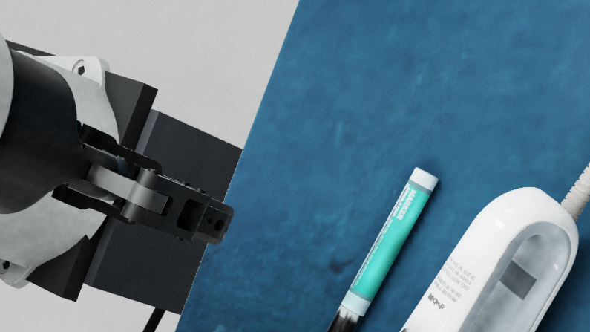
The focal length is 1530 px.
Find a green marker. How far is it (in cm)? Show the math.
Location: (414, 186)
Opposite edges: (351, 311), (427, 172)
Size in the image = sqrt((427 - 351)^2 + (311 - 172)^2) = 158 px
True size: about 9.8 cm
Depth = focal length * true size / size in the image = 1530 * 9.8 / 158 = 94.9 cm
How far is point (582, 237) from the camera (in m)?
0.878
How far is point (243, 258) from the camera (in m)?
1.045
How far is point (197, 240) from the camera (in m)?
1.202
